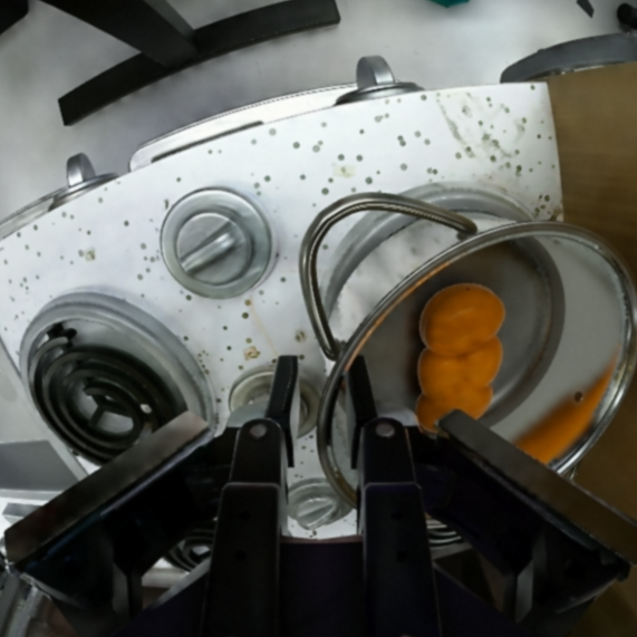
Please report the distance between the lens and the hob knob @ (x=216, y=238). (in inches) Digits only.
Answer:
6
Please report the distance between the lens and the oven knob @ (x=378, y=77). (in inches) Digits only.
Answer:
6
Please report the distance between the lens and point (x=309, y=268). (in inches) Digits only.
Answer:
4
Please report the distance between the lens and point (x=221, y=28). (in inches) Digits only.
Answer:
20
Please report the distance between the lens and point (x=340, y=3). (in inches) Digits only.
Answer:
21
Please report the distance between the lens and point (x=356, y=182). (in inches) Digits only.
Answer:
6
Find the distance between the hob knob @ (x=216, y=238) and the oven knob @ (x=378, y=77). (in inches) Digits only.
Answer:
5
